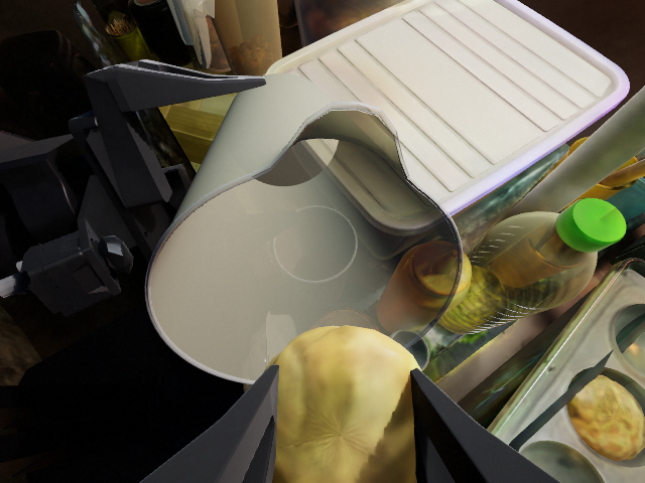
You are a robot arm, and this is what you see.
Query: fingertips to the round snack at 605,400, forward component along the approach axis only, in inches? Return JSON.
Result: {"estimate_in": 3.9}
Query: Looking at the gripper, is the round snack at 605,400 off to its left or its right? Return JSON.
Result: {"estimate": "right"}
